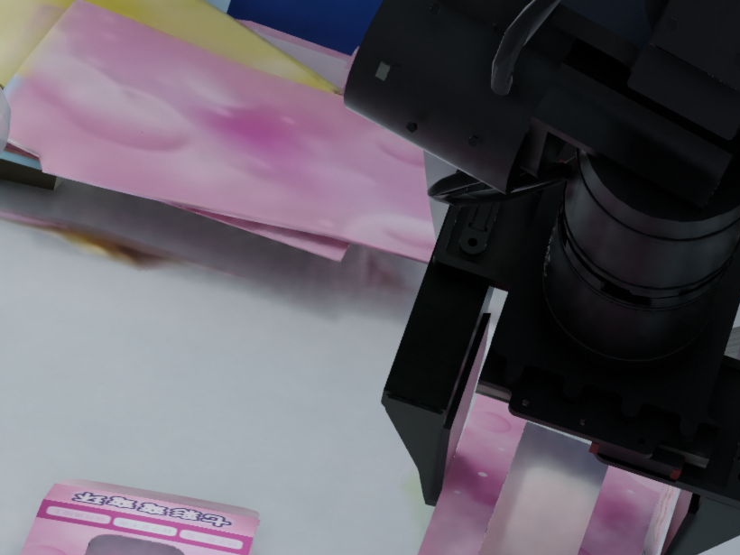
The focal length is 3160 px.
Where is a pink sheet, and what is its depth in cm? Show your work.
Location: (322, 180)
Edge pixels: (18, 69), (433, 222)
Span in the image = √((433 - 18)² + (222 - 69)²) = 442 px
True span ≈ 19.5 cm
Distance = focal length · true span / span in the image = 3160 · 19.5 / 442 = 139.4 cm
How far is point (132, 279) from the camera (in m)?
1.336
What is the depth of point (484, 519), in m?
1.079
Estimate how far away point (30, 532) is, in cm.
109.4
